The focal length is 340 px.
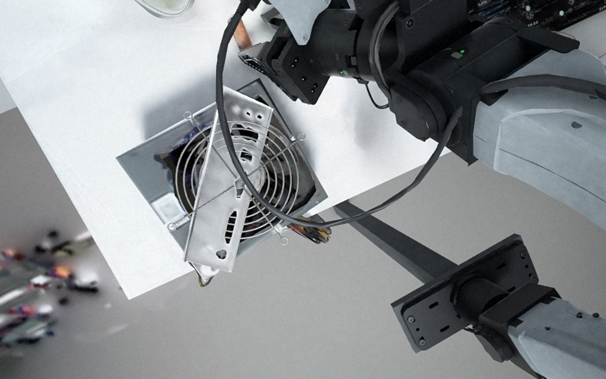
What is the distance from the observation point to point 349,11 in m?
0.287

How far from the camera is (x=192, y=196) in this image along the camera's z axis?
374 millimetres

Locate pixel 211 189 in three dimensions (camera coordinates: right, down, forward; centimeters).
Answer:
(-8.8, 0.0, 33.0)

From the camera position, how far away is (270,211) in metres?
0.276

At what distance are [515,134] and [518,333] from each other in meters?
0.239

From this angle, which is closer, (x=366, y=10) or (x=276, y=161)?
(x=366, y=10)

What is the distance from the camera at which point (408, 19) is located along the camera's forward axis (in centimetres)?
21.5

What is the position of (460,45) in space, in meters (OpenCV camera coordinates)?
(0.098, -0.089, 0.213)

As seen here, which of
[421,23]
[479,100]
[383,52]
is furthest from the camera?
[383,52]

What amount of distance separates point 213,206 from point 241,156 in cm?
5.6

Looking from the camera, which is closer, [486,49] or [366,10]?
[486,49]

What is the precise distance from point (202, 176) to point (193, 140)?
0.040m

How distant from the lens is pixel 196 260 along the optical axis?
0.334 metres

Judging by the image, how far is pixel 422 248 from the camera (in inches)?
24.65

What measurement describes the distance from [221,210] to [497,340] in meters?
0.314

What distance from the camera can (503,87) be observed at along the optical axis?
175mm

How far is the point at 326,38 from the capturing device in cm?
29.1
